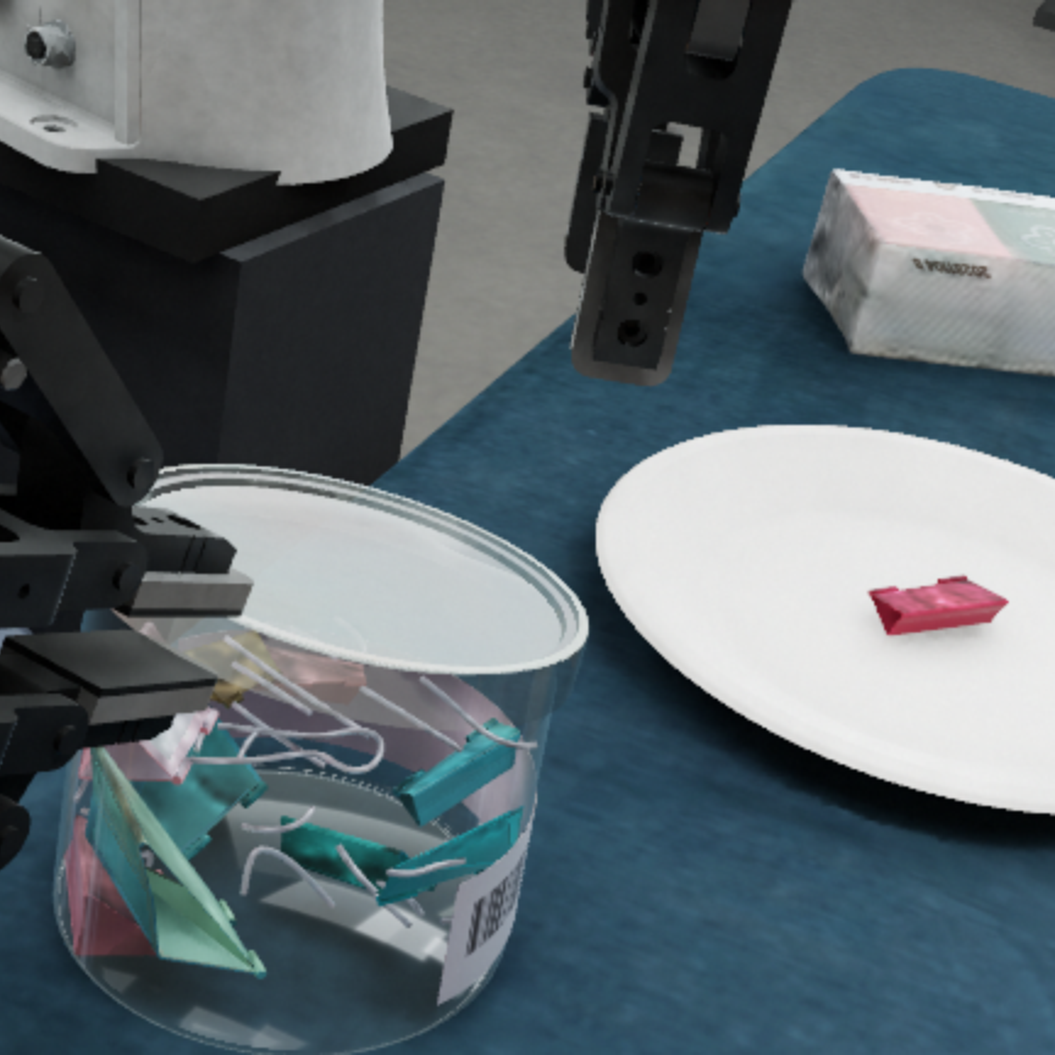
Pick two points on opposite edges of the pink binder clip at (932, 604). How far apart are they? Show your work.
True span ≈ 3.7 cm
Edge pixels: (877, 612), (998, 595)
Span in the image = √((998 - 877)² + (612 - 595)²) = 122 px
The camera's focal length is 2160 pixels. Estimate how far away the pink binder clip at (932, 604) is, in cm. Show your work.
Depth = focal length · true span / span in the image = 2160 · 3.7 / 122 = 65.5 cm
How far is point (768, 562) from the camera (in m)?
0.65
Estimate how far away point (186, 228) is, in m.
0.76
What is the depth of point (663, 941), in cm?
48.9
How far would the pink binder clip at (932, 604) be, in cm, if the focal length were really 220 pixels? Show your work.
Depth = focal length · true span / span in the image = 220 · 3.7 / 122 = 6.7 cm
